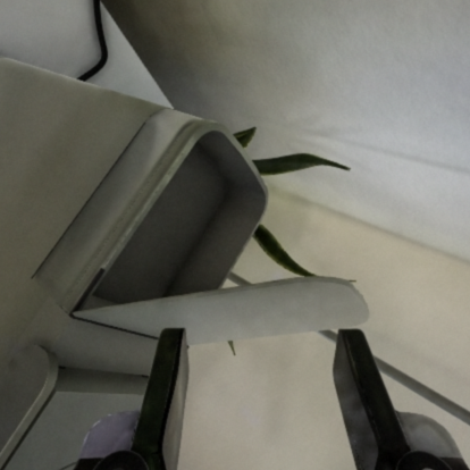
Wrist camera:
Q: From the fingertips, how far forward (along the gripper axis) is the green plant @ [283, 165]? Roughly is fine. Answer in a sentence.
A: Along the tool axis, the green plant @ [283, 165] sits beyond the tool tip by 23 centimetres.
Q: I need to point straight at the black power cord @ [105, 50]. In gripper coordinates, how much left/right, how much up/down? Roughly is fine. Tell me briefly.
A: It's 16 centimetres left and 6 centimetres up.
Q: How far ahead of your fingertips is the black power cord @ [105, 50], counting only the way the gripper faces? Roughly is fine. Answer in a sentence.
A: Counting only the direction the gripper points, the black power cord @ [105, 50] is ahead of the jaw tips by 36 centimetres.
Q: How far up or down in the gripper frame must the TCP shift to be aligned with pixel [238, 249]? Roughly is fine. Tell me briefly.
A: Shift 6 centimetres down.
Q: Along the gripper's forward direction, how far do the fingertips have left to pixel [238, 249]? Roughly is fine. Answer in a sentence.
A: Depth-wise, along the approach, pixel [238, 249] lies in front of the fingers by 14 centimetres.
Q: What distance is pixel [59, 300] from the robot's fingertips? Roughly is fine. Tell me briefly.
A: The distance separating pixel [59, 300] from the fingertips is 11 centimetres.
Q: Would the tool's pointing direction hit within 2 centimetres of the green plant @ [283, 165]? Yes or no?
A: no
